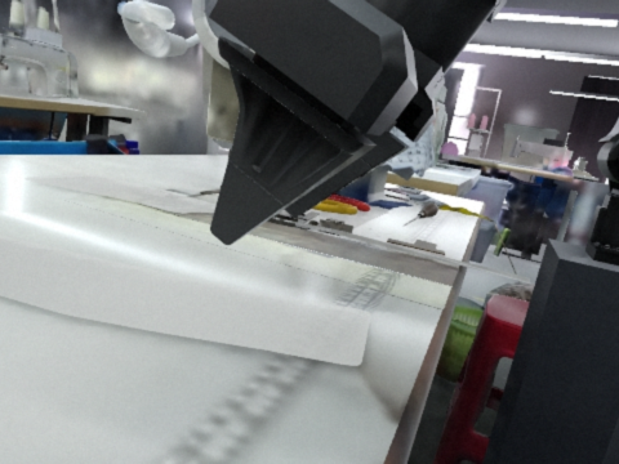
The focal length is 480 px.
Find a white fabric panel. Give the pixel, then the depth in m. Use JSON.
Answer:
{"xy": [0, 261], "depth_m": 0.239}

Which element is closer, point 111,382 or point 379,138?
point 111,382

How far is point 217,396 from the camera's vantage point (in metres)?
0.165

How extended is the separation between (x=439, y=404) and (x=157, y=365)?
168.7 centimetres

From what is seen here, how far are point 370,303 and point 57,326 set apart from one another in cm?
16.7

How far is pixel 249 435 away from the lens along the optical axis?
14.8 centimetres

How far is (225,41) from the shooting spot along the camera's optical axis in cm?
15.2

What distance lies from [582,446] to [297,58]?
59.9 cm

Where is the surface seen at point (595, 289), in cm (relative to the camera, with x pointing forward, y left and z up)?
(53.2, -30.3, -6.1)

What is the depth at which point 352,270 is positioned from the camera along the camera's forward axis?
1.133 feet

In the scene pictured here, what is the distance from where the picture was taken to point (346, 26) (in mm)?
127

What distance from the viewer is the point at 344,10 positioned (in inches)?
5.00

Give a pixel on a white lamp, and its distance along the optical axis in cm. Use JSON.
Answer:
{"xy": [147, 31], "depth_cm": 39.7}

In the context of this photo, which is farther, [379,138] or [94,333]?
[379,138]

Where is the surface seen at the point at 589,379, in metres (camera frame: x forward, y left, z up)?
(0.546, -0.306, -0.161)

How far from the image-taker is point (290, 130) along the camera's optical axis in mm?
174

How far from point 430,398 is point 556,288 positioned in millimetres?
1291

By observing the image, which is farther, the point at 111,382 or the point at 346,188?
the point at 346,188

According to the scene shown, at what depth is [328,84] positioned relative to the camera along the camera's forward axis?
0.430ft
